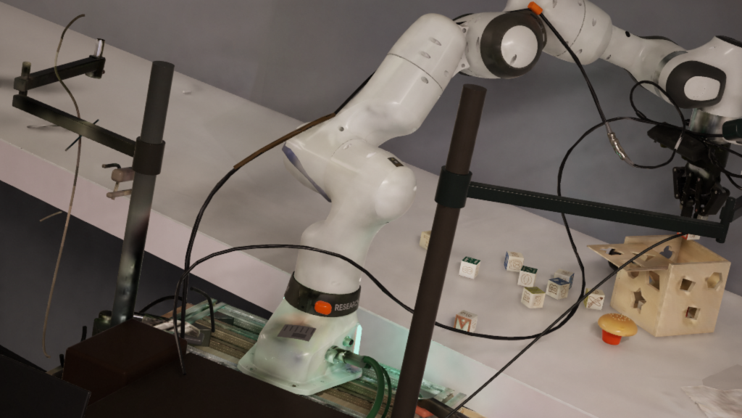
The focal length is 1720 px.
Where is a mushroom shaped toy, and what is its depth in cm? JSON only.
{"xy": [611, 326], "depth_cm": 300.6}
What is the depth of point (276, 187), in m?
3.543
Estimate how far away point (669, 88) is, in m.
2.987
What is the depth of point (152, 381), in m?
2.562
